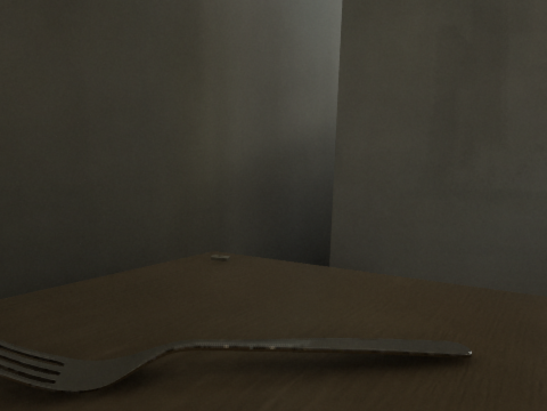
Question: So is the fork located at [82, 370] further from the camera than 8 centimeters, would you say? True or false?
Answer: True.

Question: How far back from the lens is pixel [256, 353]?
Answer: 20.8 centimeters.

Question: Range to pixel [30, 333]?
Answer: 22.8 centimeters.

